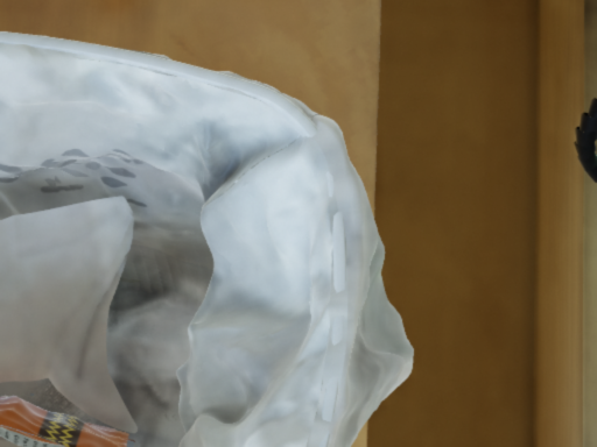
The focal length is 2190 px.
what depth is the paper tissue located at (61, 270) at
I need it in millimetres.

997 mm

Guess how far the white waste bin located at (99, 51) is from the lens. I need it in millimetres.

875 mm

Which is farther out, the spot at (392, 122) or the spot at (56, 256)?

the spot at (392, 122)

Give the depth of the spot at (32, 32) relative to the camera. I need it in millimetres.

1186 mm

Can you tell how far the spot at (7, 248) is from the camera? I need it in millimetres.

984 mm

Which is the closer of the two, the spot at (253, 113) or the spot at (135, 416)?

the spot at (253, 113)

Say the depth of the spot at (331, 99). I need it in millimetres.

1186 mm

